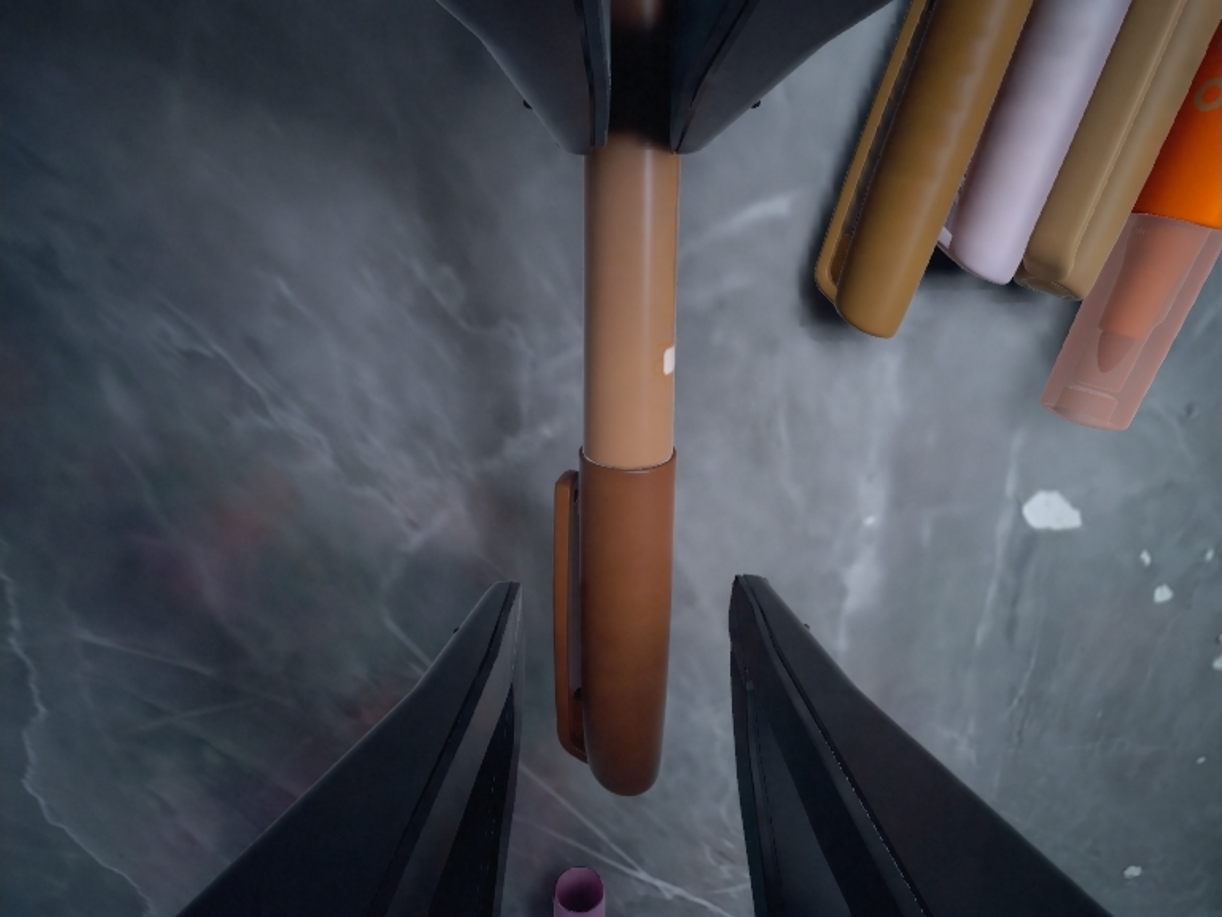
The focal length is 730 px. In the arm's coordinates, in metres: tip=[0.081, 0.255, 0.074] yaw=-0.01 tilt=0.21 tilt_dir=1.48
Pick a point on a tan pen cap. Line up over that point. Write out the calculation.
Tan pen cap: at (1120, 147)
Where the gripper would land: (621, 519)
Offset right in the image ≈ 0.074 m
Offset up in the image ≈ 0.072 m
Image right, in the arm's axes = (cos(yaw), sin(yaw)) = (cos(-0.01), sin(-0.01)) = (1.000, -0.010)
Image up, in the arm's axes = (-sin(yaw), cos(yaw)) = (0.010, 1.000)
Move = offset right × image right + offset up × image up = 0.074 × (1.000, -0.010) + 0.072 × (0.010, 1.000) = (0.075, 0.071) m
New position = tip + move = (0.081, 0.255) + (0.075, 0.071) = (0.156, 0.326) m
Length of the move = √(0.075² + 0.071²) = 0.103 m
Lined up before the move (within 0.02 m)? 0.103 ≥ 0.02, so no
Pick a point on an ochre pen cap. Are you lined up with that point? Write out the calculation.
Ochre pen cap: at (953, 39)
Where the gripper would land: (621, 519)
Offset right in the image ≈ 0.048 m
Offset up in the image ≈ 0.086 m
Image right, in the arm's axes = (cos(yaw), sin(yaw)) = (cos(-0.01), sin(-0.01)) = (1.000, -0.010)
Image up, in the arm's axes = (-sin(yaw), cos(yaw)) = (0.010, 1.000)
Move = offset right × image right + offset up × image up = 0.048 × (1.000, -0.010) + 0.086 × (0.010, 1.000) = (0.049, 0.086) m
New position = tip + move = (0.081, 0.255) + (0.049, 0.086) = (0.130, 0.341) m
Length of the move = √(0.049² + 0.086²) = 0.099 m
Lined up (within 0.02 m)? 0.099 ≥ 0.02, so no
